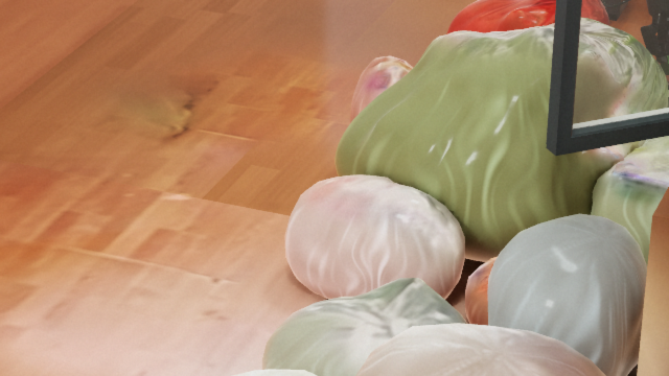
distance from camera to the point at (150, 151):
470 cm.
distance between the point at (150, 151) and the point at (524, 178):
97 cm.
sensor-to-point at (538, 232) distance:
372 cm.
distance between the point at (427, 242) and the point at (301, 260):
25 cm.
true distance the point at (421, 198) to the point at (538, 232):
39 cm.
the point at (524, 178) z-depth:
407 cm.
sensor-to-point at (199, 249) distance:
432 cm.
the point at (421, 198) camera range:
406 cm.
